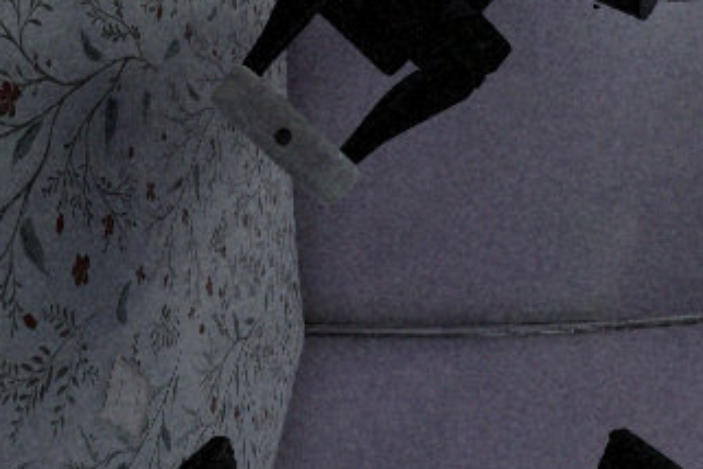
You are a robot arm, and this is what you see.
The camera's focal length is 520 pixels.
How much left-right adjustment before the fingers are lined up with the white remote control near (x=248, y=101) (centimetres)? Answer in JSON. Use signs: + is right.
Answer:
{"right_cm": -4.9}
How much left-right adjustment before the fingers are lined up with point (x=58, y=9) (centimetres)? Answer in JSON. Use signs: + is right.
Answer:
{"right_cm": -16.3}
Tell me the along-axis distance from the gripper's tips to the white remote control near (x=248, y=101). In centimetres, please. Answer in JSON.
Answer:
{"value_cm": 7.2}
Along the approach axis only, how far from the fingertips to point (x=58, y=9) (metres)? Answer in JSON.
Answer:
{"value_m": 0.139}
